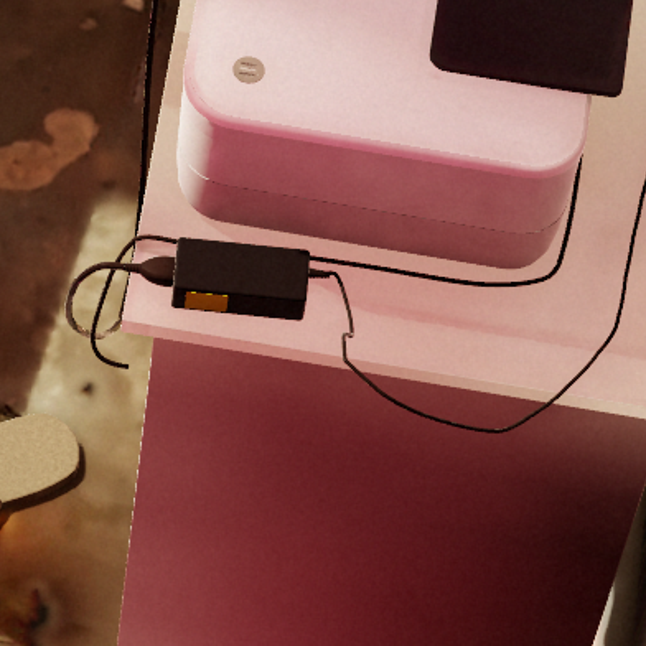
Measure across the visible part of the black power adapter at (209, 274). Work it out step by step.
Actual span ≈ 13.3 cm
Opposite edges: (123, 266), (307, 285)
Apparent span = √((307 - 123)² + (285 - 266)²) = 185 px
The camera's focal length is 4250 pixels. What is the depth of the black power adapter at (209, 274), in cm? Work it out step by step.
Depth = focal length · actual span / apparent span = 4250 · 13.3 / 185 = 305.5 cm
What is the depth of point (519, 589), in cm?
329.9
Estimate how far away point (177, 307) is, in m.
3.053
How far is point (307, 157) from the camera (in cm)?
299.2
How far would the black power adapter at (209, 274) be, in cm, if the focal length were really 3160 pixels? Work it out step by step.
Depth = focal length · actual span / apparent span = 3160 · 13.3 / 185 = 227.2 cm
